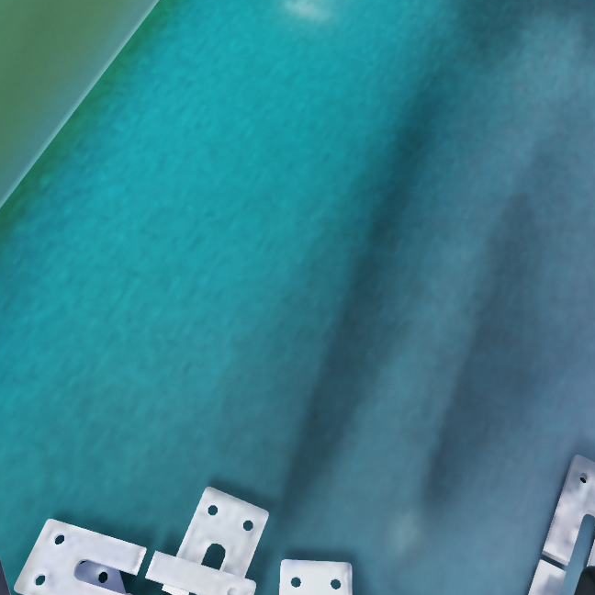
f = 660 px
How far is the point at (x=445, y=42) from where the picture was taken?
23.4 centimeters.
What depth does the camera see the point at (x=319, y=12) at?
23.7 centimeters.
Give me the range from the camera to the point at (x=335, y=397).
19.0 centimeters.
